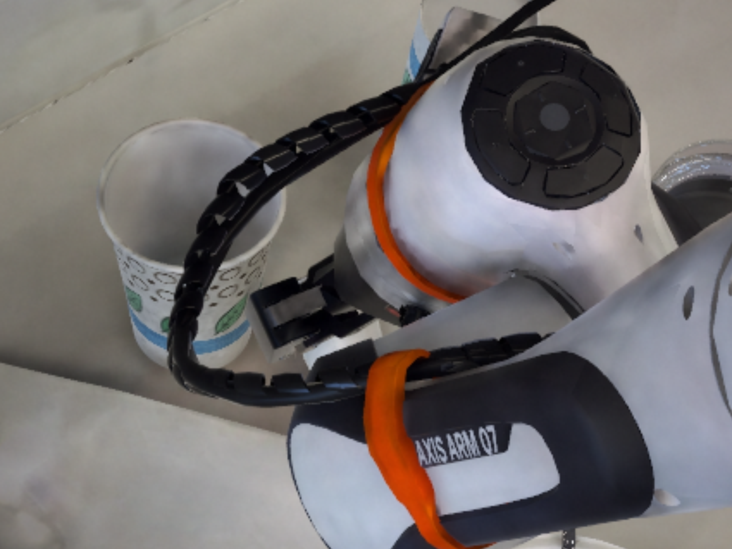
The camera sees the spot at (729, 525) at a depth of 1.78 metres.
The z-distance from the camera to the spot at (312, 93) is 1.92 metres.
From the lens, the spot at (631, 43) is about 1.94 metres away.
